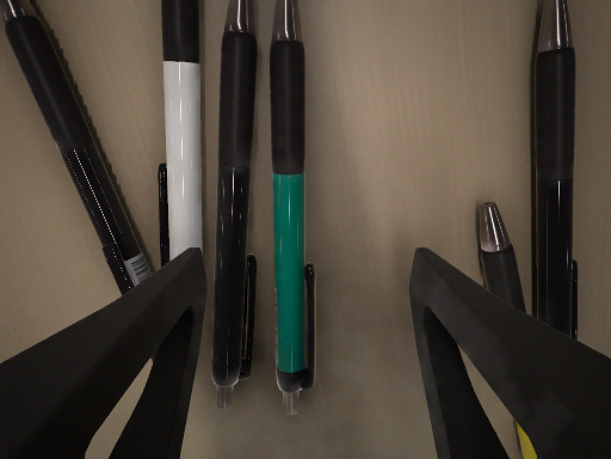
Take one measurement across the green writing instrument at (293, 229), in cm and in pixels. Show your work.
Actual size ~ 12.8 cm
Edges: (289, 40), (297, 412)
Size in pixels = sqrt((297 - 289)**2 + (412 - 40)**2) = 372 px
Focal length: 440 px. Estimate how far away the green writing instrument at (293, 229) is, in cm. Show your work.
Distance from the camera = focal length * actual size / size in pixels = 440 * 12.8 / 372 = 15.1 cm
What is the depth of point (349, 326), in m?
0.16
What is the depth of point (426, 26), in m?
0.14
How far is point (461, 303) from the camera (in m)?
0.08
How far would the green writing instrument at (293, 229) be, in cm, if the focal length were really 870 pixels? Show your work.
Distance from the camera = focal length * actual size / size in pixels = 870 * 12.8 / 372 = 29.9 cm
